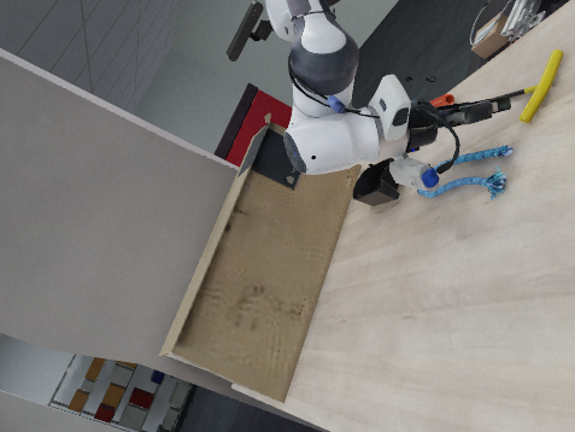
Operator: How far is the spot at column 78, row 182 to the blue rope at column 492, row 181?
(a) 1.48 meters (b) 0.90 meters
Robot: a
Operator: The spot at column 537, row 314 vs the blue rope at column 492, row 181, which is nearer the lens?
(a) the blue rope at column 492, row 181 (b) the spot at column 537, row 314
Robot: b
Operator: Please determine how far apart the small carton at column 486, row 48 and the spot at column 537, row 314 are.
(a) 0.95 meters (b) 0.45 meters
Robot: a
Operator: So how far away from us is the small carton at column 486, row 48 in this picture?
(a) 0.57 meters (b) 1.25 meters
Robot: b
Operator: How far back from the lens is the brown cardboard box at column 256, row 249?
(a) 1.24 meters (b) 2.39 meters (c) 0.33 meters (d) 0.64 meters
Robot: a
